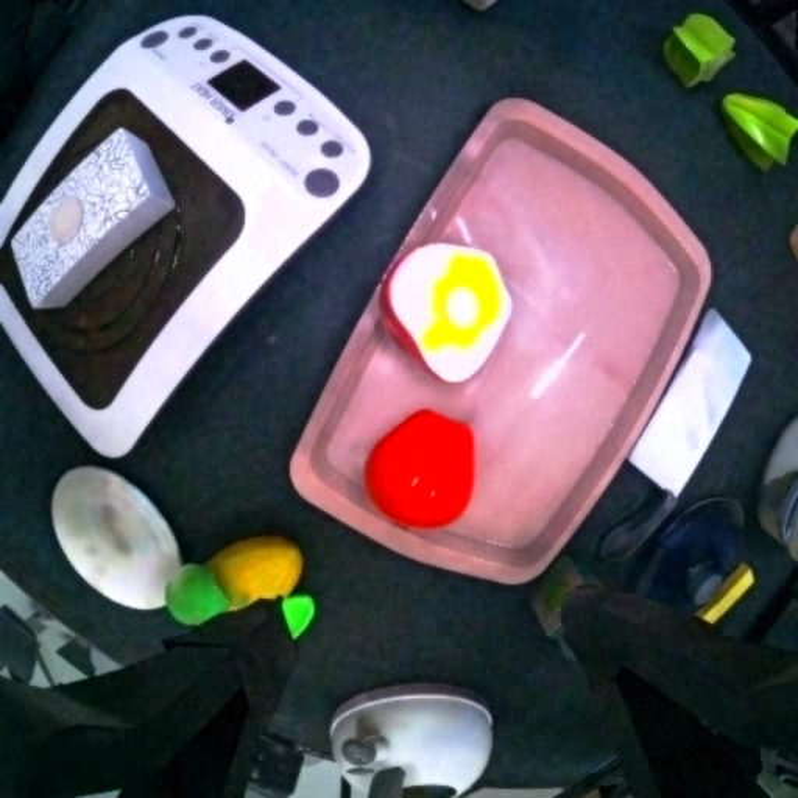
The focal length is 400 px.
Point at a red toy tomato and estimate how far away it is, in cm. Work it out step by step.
Location: (413, 494)
Endpoints: (419, 410), (419, 528)
Span in the image = 528 - 410 = 118 px
Actual span ≈ 5.2 cm
Distance from the camera = focal length × actual span / span in the image = 400 × 5.2 / 118 = 17.6 cm
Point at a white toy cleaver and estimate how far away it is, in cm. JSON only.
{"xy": [716, 343], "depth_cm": 18.3}
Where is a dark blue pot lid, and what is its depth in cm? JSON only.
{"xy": [664, 571], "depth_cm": 20.5}
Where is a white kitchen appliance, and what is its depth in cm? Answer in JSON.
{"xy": [141, 340], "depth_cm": 13.7}
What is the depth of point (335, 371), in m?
0.165
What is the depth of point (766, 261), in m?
0.177
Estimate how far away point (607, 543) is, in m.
0.200
